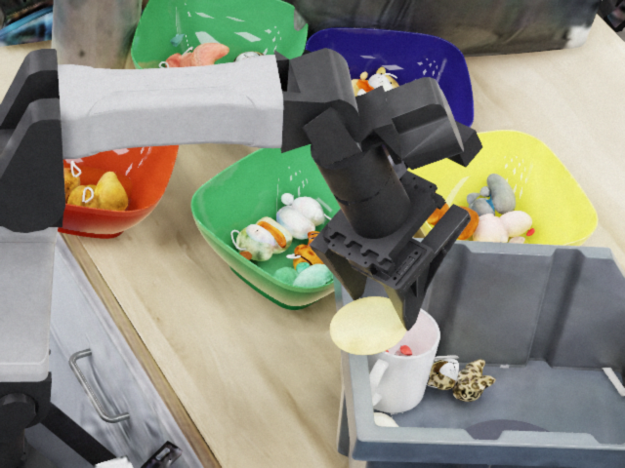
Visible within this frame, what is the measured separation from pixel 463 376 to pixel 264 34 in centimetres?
58.1

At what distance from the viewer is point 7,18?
2340 mm

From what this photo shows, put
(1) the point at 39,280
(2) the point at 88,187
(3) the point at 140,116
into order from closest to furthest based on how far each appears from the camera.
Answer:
(3) the point at 140,116
(1) the point at 39,280
(2) the point at 88,187

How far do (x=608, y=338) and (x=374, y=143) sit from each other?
525 mm

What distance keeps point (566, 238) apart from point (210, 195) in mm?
404

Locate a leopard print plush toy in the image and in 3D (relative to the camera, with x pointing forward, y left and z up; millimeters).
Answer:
(448,369), at (1979, -139, -138)

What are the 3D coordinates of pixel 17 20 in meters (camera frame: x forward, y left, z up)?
(2.350, 0.358, 0.258)

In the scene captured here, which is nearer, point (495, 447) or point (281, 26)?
point (495, 447)

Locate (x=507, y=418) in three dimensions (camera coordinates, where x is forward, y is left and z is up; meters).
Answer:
(1.999, -0.201, -0.191)

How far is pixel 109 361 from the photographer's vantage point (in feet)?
6.968

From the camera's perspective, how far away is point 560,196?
2.200 metres

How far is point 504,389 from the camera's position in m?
2.029

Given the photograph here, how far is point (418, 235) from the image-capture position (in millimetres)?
2205

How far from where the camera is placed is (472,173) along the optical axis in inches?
87.98

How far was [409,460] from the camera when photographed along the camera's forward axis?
176.8cm

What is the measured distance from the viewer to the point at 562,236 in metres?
2.183

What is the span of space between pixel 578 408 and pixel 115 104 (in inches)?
27.62

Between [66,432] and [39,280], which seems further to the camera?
[66,432]
